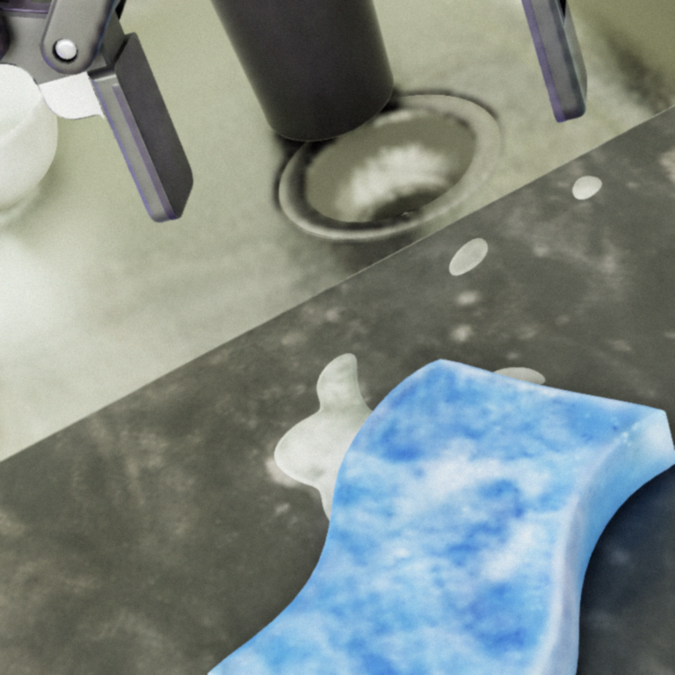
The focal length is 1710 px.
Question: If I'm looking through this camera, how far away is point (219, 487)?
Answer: 0.477 m.

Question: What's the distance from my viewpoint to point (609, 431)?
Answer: 0.421 m.

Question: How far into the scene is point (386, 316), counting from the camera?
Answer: 0.511 m.

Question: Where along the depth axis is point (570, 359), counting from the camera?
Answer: 0.474 m.

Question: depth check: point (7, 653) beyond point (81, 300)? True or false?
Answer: False.

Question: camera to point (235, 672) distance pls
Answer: 0.399 m.

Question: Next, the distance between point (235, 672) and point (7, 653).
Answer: 0.084 m.

